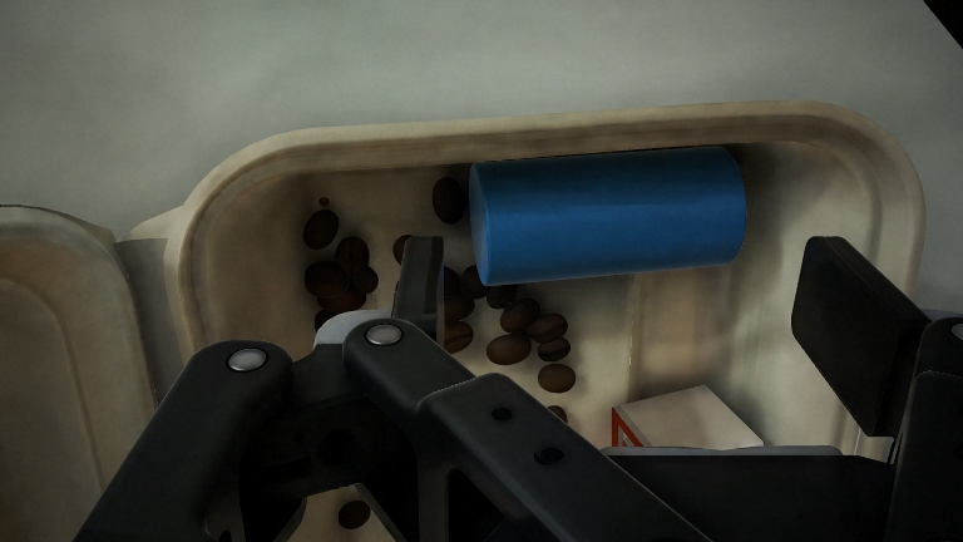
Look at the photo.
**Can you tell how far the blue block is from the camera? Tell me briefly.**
It's roughly 18.2 centimeters from the lens.

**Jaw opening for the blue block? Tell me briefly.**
Roughly 2.8 centimeters.

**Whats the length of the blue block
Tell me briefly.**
Somewhere around 6.2 centimeters.

